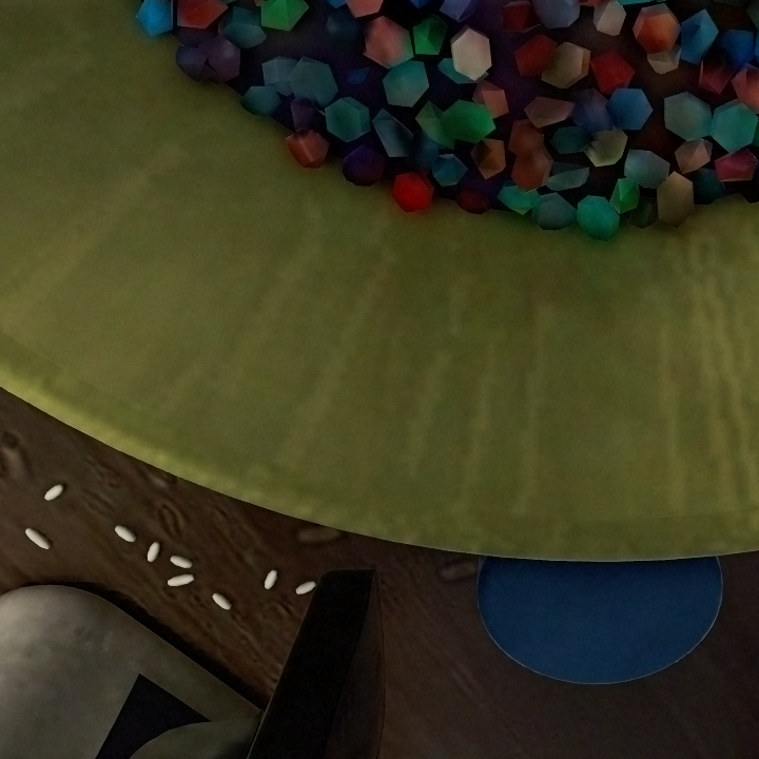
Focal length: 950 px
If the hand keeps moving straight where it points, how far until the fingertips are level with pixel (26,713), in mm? 31
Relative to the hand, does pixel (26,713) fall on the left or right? left
